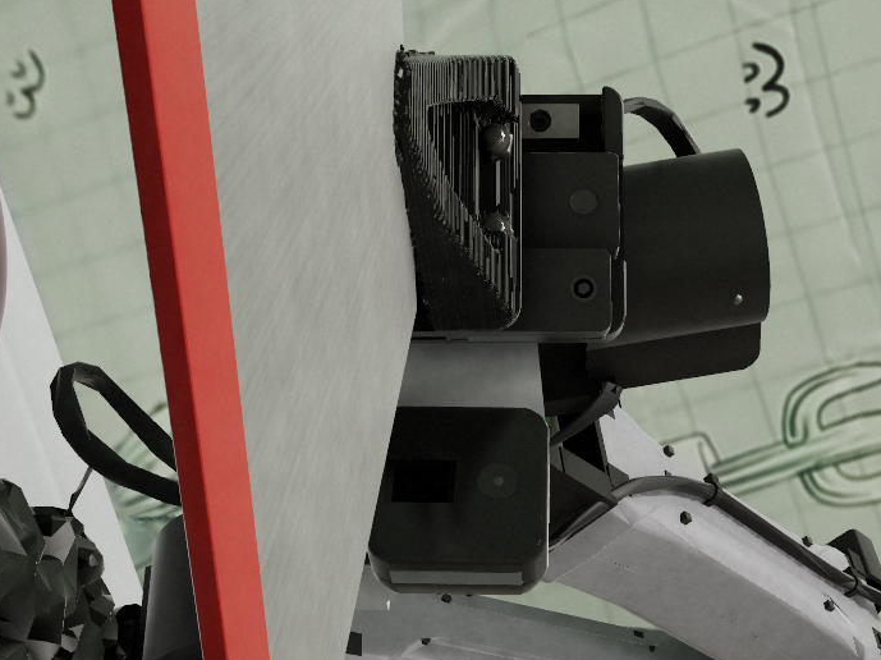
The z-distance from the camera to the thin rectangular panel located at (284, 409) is 15.1 centimeters.
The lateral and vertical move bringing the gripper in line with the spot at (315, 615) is 2.4 centimeters left and 5.8 centimeters down.
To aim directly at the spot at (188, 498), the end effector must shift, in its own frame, down.
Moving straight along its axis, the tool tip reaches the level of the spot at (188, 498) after 4.0 centimeters.
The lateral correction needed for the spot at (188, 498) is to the left.
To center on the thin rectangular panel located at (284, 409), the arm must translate left.
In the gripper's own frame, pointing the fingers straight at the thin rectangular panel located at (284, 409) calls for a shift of 2.5 centimeters left and 2.6 centimeters down.
